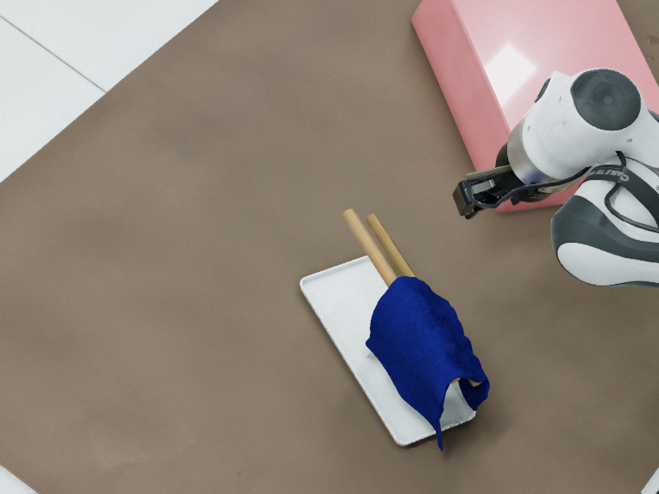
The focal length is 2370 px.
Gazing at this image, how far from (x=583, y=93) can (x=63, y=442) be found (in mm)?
692

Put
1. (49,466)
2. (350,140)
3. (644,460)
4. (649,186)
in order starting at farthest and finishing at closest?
1. (350,140)
2. (644,460)
3. (49,466)
4. (649,186)

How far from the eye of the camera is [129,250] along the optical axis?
2751mm

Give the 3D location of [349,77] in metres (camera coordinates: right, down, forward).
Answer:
(0.025, -0.213, 2.982)

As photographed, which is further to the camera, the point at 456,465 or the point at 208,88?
the point at 208,88

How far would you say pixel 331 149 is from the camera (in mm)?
2906

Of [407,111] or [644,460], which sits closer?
[644,460]

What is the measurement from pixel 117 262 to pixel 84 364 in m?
0.15

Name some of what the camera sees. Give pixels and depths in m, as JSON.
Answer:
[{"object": "blue towel", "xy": [431, 355], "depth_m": 2.595}]

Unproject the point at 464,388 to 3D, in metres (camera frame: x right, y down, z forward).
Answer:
(0.153, 0.160, 2.693)

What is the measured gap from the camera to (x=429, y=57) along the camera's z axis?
119.20 inches

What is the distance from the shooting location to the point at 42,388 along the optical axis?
2.62m

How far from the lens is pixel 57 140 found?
111.01 inches

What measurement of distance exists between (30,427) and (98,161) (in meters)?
0.38

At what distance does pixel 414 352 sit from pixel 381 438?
124 millimetres

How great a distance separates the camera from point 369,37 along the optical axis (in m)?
3.03

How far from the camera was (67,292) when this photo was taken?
2.70 m

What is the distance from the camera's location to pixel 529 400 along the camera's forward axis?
9.041 ft
